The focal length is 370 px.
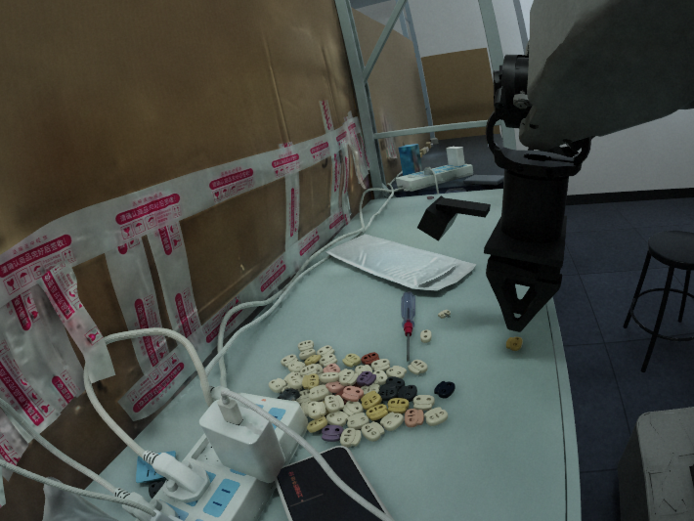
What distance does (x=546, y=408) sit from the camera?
10.73 inches

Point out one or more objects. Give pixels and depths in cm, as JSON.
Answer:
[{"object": "charger cable", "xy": [316, 455], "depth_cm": 17.5}, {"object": "white paper packaging", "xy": [438, 266], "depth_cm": 54.9}, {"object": "white charger block", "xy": [247, 448], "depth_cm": 21.7}]

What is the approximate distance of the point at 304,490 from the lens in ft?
0.77

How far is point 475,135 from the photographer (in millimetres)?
1964

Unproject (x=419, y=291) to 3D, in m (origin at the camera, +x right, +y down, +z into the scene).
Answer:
(0.101, 0.044, 0.512)

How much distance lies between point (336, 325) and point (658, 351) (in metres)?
1.47

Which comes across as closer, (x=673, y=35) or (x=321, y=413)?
(x=673, y=35)

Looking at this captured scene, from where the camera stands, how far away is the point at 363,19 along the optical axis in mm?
1091

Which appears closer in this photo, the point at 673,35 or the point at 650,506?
the point at 673,35

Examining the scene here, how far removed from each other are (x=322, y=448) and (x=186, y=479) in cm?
11.9

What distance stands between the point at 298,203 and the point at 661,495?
0.97 metres

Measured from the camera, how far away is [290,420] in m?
0.29

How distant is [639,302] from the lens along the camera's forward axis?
1.43 metres

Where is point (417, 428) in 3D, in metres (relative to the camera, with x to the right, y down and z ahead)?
(0.060, 0.145, 0.294)

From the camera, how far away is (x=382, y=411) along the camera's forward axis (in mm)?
312

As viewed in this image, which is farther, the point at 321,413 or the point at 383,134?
the point at 383,134

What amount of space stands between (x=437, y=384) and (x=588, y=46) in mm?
304

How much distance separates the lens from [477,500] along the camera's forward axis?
0.704ft
